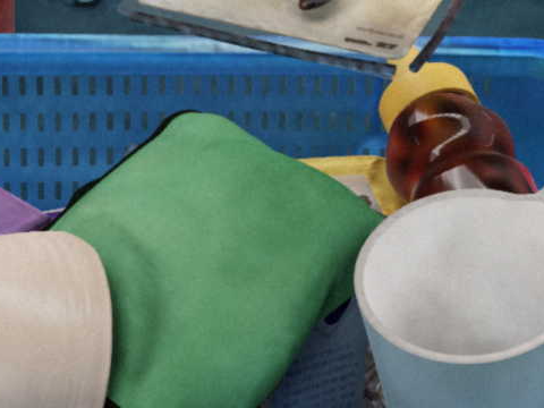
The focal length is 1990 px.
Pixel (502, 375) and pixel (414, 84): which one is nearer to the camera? pixel (502, 375)
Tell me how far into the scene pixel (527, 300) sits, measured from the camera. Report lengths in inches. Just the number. 29.0
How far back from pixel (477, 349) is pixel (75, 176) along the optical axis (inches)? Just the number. 4.9
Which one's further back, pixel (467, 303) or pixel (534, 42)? pixel (534, 42)
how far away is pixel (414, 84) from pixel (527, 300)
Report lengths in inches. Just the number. 5.5
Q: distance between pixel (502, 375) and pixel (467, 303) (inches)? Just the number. 3.3
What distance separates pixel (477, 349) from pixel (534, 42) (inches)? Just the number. 7.1
